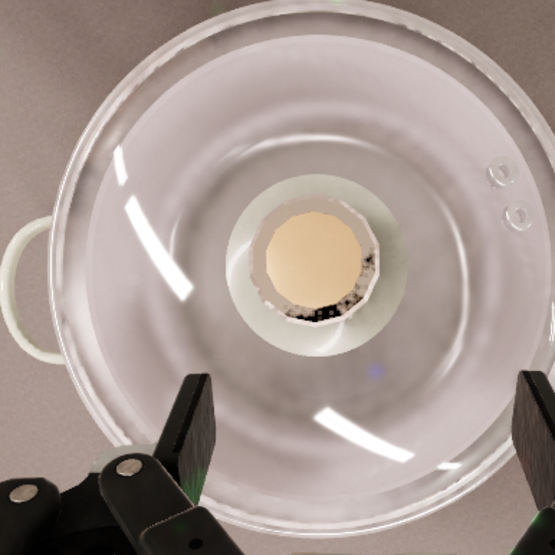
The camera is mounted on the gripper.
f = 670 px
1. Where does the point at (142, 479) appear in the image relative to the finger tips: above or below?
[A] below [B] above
[A] below
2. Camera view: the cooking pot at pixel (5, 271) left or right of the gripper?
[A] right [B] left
[B] left
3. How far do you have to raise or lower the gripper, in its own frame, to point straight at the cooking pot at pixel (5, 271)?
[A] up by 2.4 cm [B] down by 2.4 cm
[B] down by 2.4 cm
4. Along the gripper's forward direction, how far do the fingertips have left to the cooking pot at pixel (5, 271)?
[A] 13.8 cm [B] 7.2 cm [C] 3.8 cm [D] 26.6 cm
[A] 13.8 cm
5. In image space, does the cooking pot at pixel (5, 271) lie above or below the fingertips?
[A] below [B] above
[B] above
